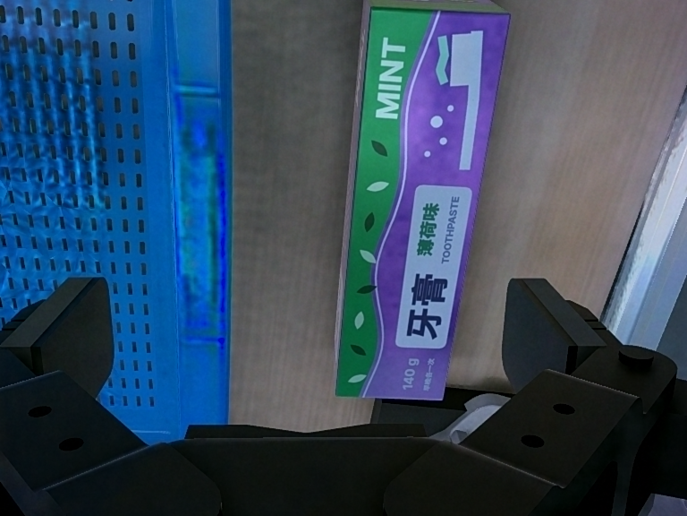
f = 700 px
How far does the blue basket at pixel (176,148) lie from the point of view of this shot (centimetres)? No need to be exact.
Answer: roughly 22 centimetres
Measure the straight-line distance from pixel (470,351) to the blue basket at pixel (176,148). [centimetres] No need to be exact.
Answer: roughly 23 centimetres
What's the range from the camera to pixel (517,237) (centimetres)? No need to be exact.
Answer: roughly 36 centimetres
